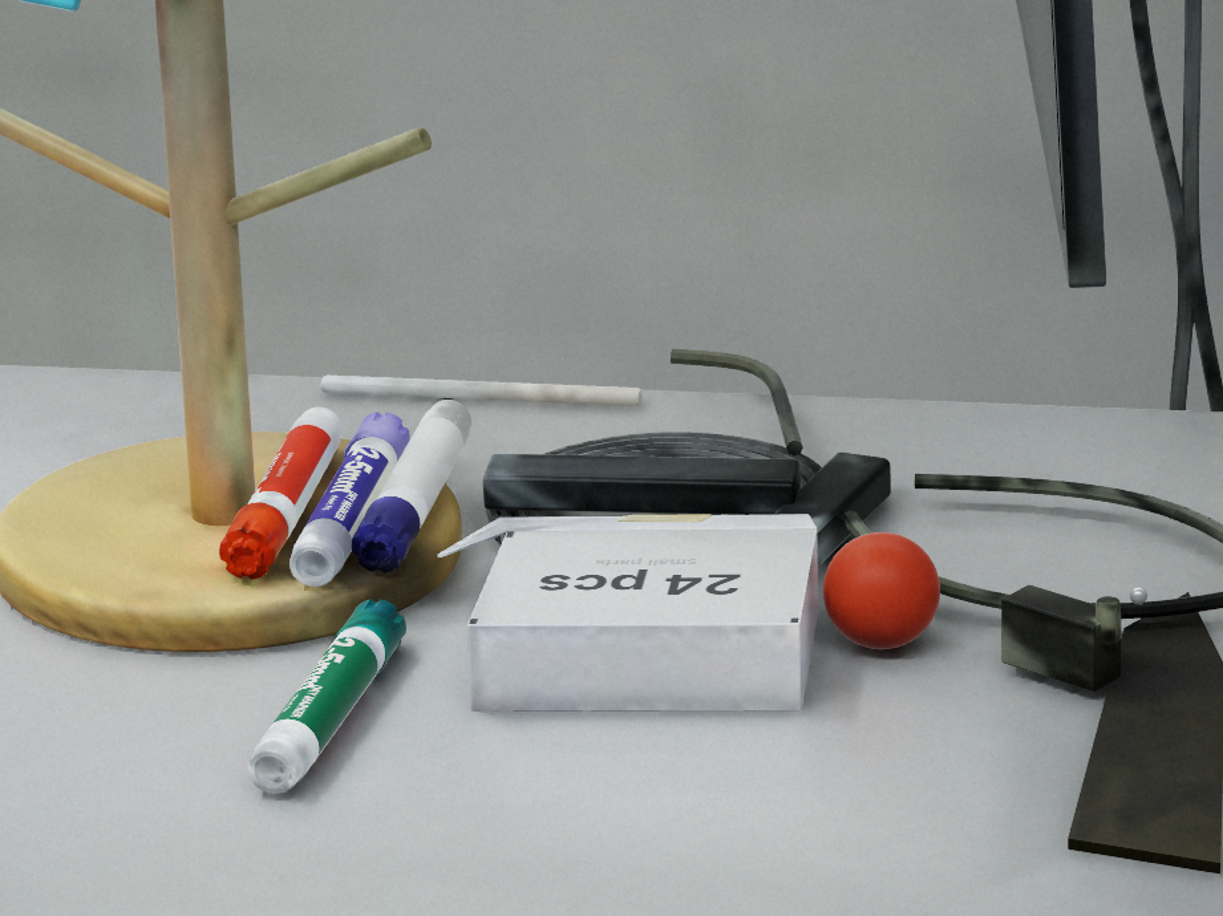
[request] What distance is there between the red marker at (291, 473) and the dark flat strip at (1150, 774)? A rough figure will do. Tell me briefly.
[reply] About 1 foot apart.
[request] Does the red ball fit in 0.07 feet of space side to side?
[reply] nope
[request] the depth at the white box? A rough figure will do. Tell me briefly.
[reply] It's about 6 feet away.
